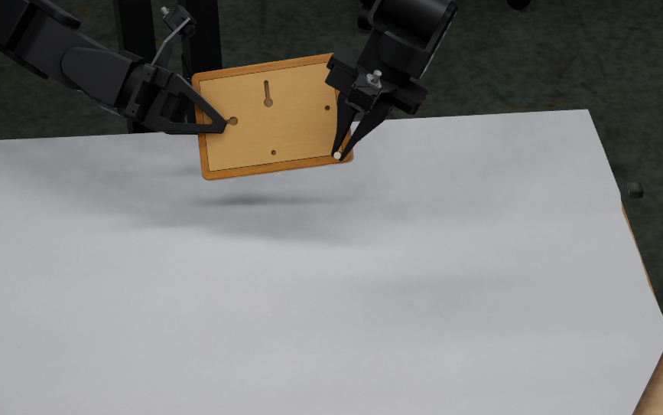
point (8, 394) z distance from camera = 1.41m
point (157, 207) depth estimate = 1.63m
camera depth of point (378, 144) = 1.71m
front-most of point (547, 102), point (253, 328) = point (253, 328)
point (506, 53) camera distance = 3.15m
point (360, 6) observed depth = 3.30m
